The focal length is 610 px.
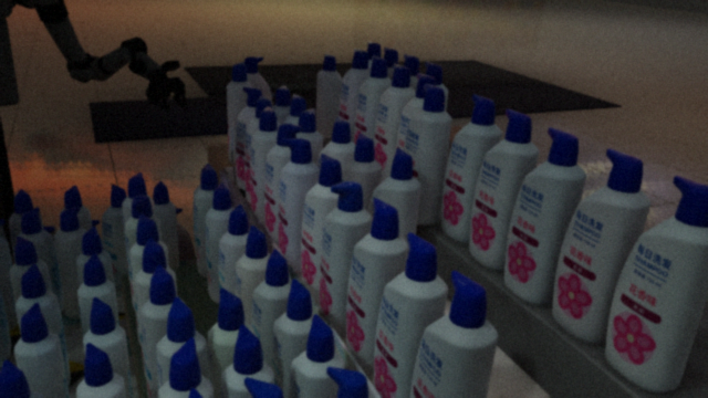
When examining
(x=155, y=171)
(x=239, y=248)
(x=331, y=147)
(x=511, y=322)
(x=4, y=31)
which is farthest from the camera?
(x=155, y=171)

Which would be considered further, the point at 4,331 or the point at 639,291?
the point at 4,331

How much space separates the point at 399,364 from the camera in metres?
0.714

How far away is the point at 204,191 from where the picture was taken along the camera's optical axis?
4.148 ft

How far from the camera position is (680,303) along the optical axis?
0.641 metres

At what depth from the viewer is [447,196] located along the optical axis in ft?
3.384

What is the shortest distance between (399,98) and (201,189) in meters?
0.453

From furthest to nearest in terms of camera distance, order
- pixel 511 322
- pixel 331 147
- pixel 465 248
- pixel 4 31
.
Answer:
1. pixel 4 31
2. pixel 331 147
3. pixel 465 248
4. pixel 511 322

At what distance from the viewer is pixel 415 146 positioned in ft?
3.411

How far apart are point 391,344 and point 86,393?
0.423 metres

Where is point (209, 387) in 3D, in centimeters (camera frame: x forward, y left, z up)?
(71.9, 17.1, -22.4)

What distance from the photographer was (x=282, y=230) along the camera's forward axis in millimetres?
1089

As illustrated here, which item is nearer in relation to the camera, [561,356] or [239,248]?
[561,356]

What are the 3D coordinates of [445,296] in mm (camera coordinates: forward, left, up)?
(689, -104, -111)

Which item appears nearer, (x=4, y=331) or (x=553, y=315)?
(x=553, y=315)

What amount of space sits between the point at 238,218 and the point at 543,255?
52.6cm

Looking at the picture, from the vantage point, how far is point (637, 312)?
0.681 m

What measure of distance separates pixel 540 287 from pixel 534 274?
0.067 feet

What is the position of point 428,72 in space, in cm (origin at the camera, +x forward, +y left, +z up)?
(122.5, -15.1, 25.6)

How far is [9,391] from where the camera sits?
2.523 ft

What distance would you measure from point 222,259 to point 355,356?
36.4 cm

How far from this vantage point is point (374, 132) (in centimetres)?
129.3

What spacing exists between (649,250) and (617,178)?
0.311 feet
